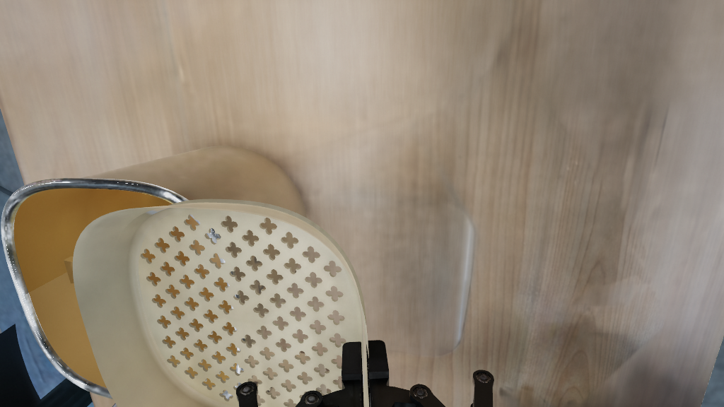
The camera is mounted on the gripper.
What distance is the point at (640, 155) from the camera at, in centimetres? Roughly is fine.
Around 26 cm.
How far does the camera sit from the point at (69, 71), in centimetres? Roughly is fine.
Depth: 33 cm.
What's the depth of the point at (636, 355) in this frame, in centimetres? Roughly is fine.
31 cm, roughly.
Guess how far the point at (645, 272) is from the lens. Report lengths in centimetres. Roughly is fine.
I'd estimate 29 cm.
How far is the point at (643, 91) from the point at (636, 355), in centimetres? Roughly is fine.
About 20 cm.
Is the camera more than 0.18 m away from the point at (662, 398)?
yes
